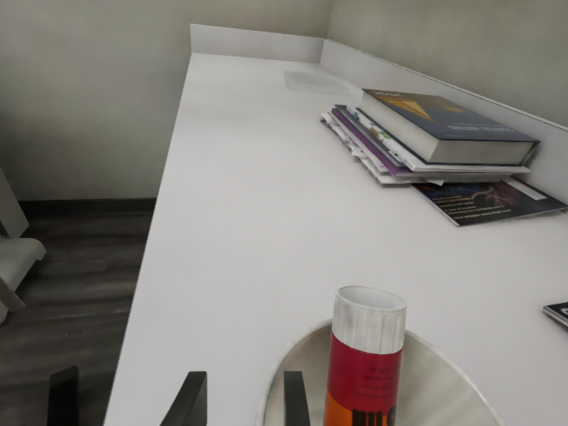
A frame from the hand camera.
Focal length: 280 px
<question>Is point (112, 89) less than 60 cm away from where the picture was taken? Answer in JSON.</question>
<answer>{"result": false}</answer>
